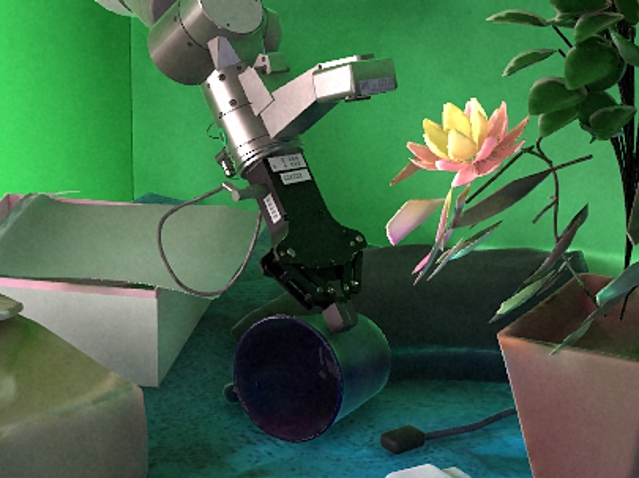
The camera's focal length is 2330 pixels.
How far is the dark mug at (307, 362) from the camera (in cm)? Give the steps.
Actual size ≈ 12.3 cm
Edges: (245, 411), (367, 318)
Size in pixels = √((367 - 245)² + (411 - 318)²) = 153 px
Distance from the camera = focal length · actual size / size in pixels = 2330 · 12.3 / 153 = 187.3 cm
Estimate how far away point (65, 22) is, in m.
2.32
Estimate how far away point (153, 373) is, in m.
1.87
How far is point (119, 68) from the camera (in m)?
2.30
